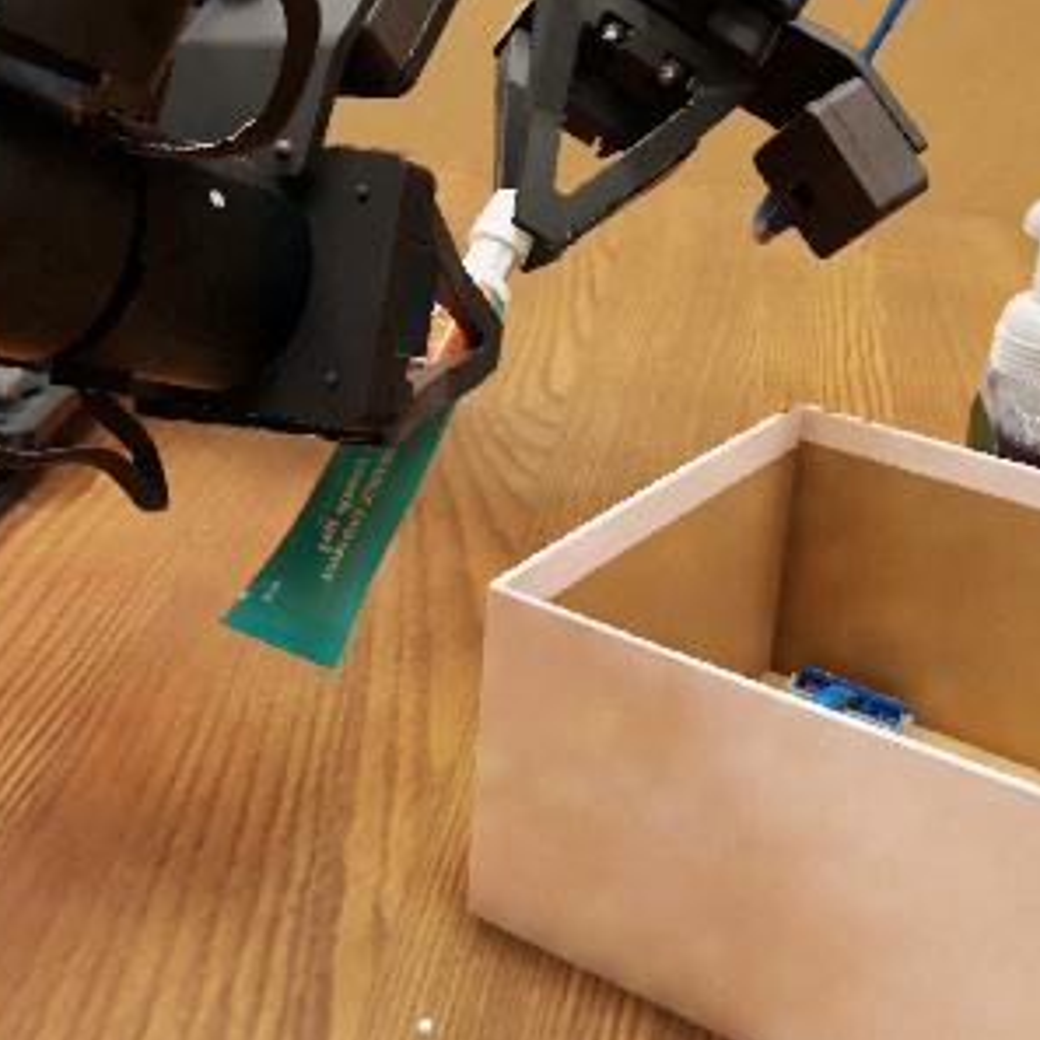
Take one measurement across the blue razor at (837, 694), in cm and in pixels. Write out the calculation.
True size ≈ 3.8 cm
Edges: (797, 679), (899, 719)
Apparent size = √((899 − 797)² + (719 − 679)²) = 110 px
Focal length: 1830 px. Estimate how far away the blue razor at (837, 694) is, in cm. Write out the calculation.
Distance from the camera = focal length × true size / apparent size = 1830 × 3.8 / 110 = 63.2 cm
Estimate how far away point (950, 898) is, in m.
0.421
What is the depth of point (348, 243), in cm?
43.0
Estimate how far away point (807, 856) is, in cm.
44.0
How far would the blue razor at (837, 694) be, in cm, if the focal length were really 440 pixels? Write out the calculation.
Distance from the camera = focal length × true size / apparent size = 440 × 3.8 / 110 = 15.2 cm
